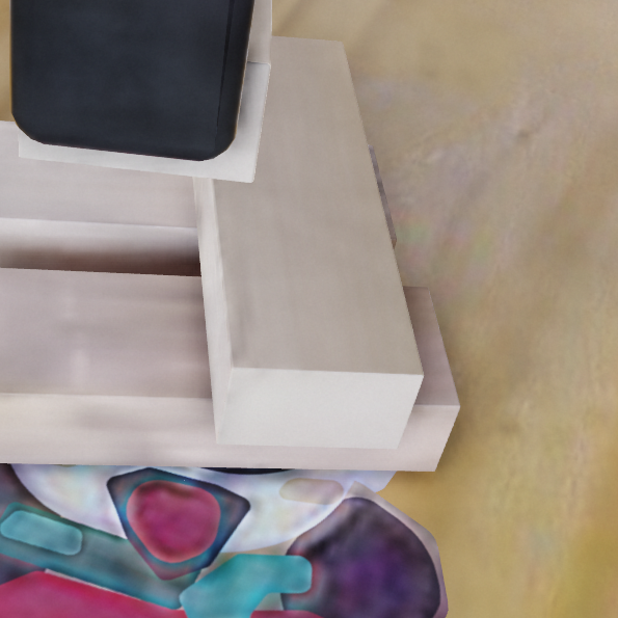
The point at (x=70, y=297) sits 18 cm from the camera.
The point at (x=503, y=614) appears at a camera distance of 17 cm.
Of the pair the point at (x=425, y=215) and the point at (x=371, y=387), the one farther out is the point at (x=425, y=215).
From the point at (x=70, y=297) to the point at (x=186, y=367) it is 2 cm.
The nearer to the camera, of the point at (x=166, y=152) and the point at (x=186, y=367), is the point at (x=166, y=152).
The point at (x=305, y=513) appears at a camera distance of 18 cm.
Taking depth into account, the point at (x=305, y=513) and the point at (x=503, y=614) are 3 cm apart.
